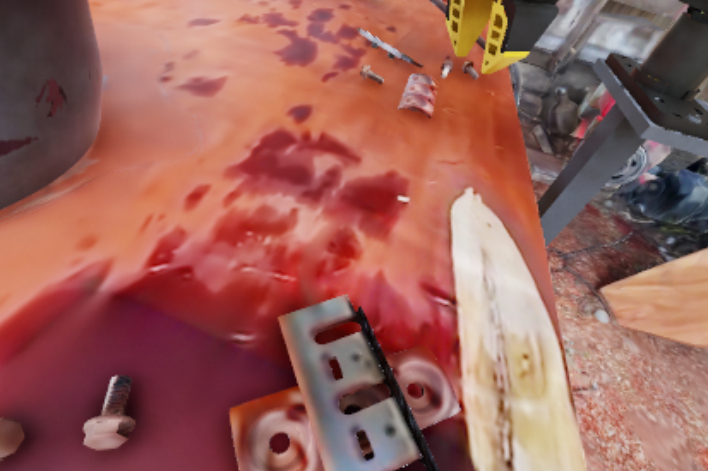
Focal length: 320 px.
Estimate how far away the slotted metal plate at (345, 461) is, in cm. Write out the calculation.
Actual size: about 3.2 cm
Opposite edges: (317, 445), (412, 415)
Apparent size = sqrt((412 - 317)^2 + (445 - 415)^2) = 100 px
Depth = focal length * actual size / apparent size = 320 * 3.2 / 100 = 10.2 cm
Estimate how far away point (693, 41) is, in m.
0.316
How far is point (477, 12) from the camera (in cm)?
32.3
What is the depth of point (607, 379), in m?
1.062
